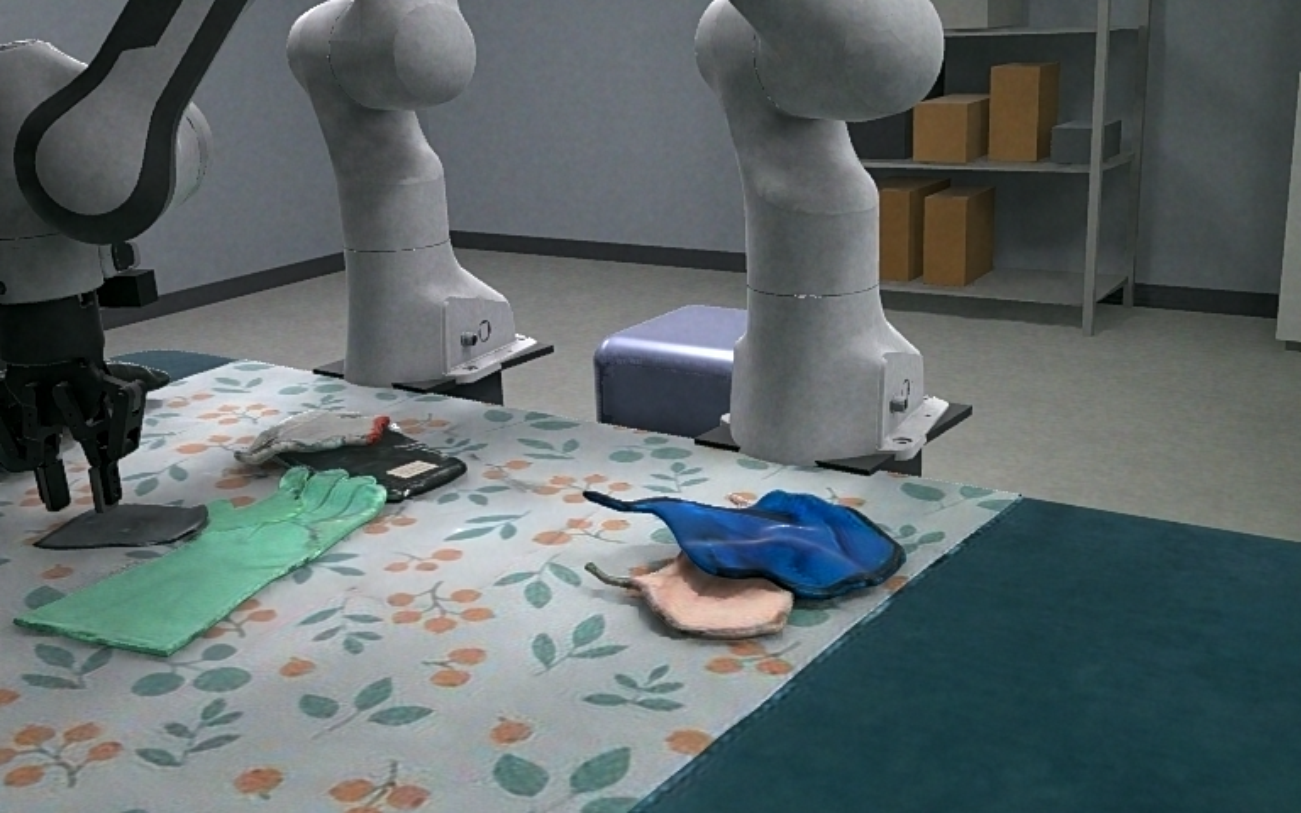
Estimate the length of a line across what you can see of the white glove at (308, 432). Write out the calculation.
Physical size ≈ 12.1 cm
Endpoints: (252, 442), (389, 419)
Apparent size = √((389 - 252)² + (442 - 419)²) = 139 px
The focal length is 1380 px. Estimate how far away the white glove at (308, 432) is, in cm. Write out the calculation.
Distance = focal length × physical size / apparent size = 1380 × 12.1 / 139 = 120.1 cm
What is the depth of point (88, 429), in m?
1.044
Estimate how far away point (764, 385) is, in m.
1.155
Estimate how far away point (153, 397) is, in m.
1.434
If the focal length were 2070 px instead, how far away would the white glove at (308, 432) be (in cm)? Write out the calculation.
Distance = focal length × physical size / apparent size = 2070 × 12.1 / 139 = 180.2 cm
